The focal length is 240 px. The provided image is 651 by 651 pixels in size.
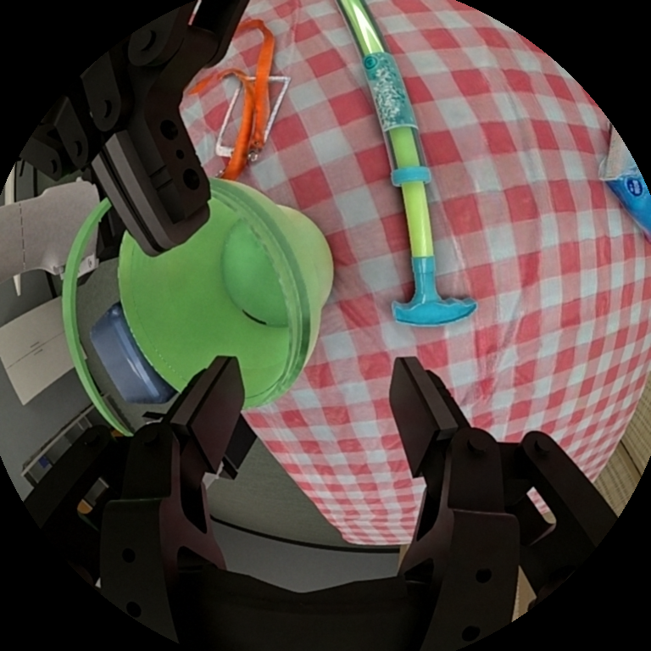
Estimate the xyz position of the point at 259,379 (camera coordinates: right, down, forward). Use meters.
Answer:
(-0.046, 0.038, 0.164)

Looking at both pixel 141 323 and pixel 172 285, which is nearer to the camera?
pixel 141 323

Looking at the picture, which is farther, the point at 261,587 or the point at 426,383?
the point at 426,383

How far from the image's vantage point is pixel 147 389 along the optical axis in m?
0.338

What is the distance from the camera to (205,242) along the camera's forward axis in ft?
0.641

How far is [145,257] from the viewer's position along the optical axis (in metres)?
0.137

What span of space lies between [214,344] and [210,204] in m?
0.118

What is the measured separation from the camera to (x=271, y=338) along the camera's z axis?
0.743 feet

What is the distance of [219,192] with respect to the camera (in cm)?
9.1

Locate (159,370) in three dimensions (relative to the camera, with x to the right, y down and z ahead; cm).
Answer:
(-12.3, 3.3, 14.8)

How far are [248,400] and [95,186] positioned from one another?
1.409 feet

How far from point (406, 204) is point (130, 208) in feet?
0.564

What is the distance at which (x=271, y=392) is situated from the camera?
12.2 cm

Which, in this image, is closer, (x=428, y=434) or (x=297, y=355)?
(x=428, y=434)

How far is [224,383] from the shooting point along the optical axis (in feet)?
0.231

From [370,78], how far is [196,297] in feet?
0.805

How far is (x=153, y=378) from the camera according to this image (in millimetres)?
341
